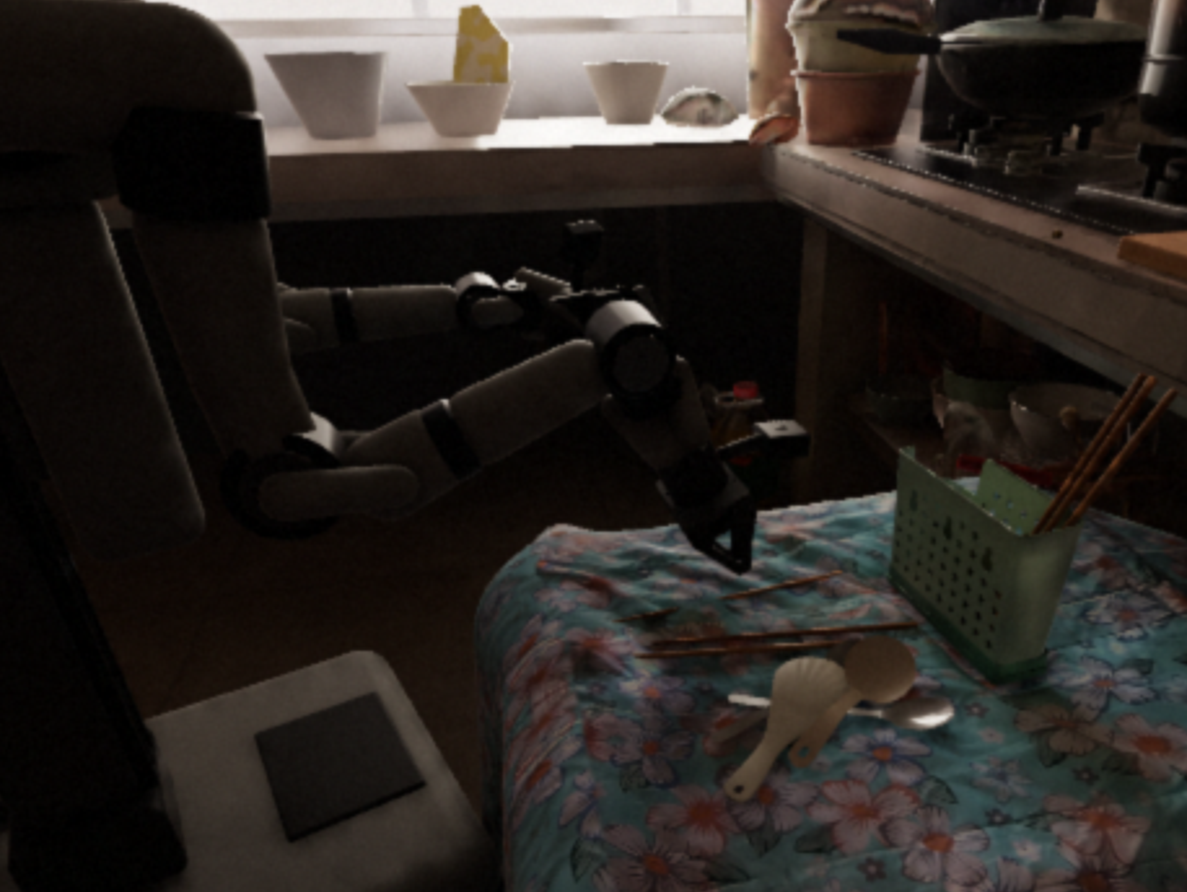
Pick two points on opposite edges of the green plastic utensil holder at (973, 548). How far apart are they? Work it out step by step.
True size ≈ 15.0 cm
Edge pixels: (951, 624), (999, 464)
Size in pixels = sqrt((999 - 951)^2 + (624 - 464)^2) = 167 px
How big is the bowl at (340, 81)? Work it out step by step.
True size ≈ 18.3 cm
Edge pixels: (285, 95), (383, 95)
Size in pixels = 383 - 285 = 98 px
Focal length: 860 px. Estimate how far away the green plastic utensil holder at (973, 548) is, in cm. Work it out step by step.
Distance = focal length * true size / size in pixels = 860 * 15.0 / 167 = 77.2 cm
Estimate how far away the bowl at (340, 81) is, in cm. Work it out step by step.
Distance = focal length * true size / size in pixels = 860 * 18.3 / 98 = 160.6 cm
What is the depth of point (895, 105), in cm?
151.3
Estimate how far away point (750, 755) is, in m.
0.680
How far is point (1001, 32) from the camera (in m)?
1.210
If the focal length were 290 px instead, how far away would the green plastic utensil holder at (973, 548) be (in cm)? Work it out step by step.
Distance = focal length * true size / size in pixels = 290 * 15.0 / 167 = 26.0 cm
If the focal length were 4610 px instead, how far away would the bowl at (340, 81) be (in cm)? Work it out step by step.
Distance = focal length * true size / size in pixels = 4610 * 18.3 / 98 = 860.8 cm
